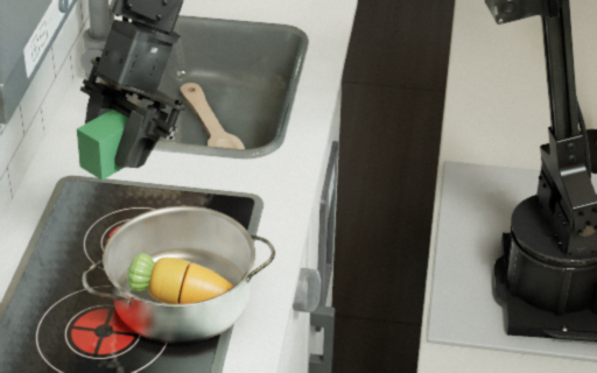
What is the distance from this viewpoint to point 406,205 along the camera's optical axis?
2.060 m

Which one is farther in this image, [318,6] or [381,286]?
[381,286]

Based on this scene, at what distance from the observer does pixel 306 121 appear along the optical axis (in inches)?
50.46

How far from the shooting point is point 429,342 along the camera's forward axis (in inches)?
47.78

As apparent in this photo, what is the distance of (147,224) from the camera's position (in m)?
1.083

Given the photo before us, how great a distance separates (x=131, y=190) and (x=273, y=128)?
230 mm

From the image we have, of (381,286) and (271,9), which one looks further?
(381,286)

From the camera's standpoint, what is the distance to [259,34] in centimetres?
141.4

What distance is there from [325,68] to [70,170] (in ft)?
0.992

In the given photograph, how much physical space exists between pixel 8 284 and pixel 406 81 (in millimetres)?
1353

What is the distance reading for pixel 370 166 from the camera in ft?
7.021

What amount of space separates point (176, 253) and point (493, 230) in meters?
0.380

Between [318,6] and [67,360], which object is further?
[318,6]

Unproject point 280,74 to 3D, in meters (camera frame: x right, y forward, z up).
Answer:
(-0.020, 1.426, 0.124)

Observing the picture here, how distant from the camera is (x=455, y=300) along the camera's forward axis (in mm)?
1253

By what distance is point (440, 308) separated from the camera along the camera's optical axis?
1.244 metres

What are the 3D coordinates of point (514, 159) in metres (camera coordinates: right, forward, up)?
(0.241, 1.442, 0.031)

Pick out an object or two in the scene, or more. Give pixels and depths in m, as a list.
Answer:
- green block [104,147]: 0.988 m
- wooden spoon [197,104]: 1.387 m
- pot [234,257]: 1.090 m
